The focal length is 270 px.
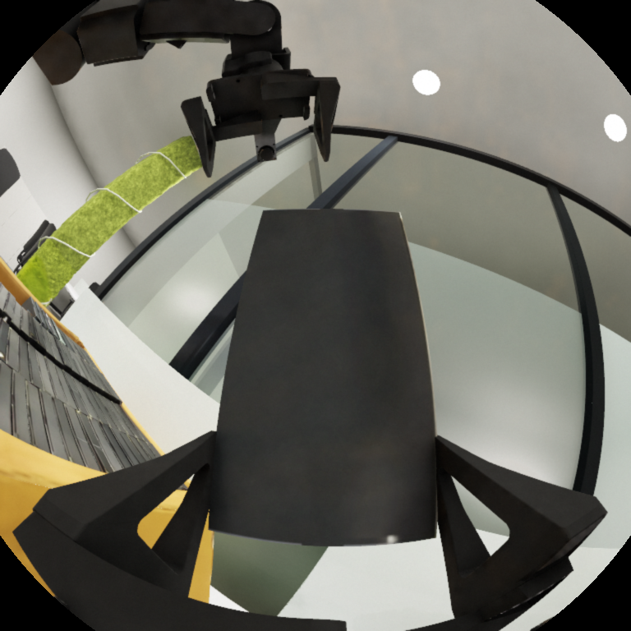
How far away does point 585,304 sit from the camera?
0.47 metres

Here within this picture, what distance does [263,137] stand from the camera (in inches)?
10.55

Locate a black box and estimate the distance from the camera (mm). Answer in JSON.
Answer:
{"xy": [317, 309], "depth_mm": 127}

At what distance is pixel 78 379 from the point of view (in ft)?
0.77

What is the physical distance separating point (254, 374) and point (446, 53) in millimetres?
1524

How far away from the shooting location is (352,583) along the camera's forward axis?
232mm

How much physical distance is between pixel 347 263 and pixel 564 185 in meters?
1.59

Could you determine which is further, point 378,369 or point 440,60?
point 440,60

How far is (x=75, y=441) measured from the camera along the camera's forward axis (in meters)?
0.12

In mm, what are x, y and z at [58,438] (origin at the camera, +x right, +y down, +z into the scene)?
(-177, 85, 107)

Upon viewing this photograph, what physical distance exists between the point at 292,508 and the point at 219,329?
20.84 inches

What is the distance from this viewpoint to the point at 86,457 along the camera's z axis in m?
0.12

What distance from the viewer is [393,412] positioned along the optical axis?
10.1 centimetres

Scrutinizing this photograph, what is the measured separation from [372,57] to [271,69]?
132.9 cm

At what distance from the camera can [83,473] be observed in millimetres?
94

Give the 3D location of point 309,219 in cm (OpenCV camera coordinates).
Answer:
(-0.4, -6.1, 16.1)

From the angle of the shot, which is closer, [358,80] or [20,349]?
[20,349]

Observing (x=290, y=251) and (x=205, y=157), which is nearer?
(x=290, y=251)
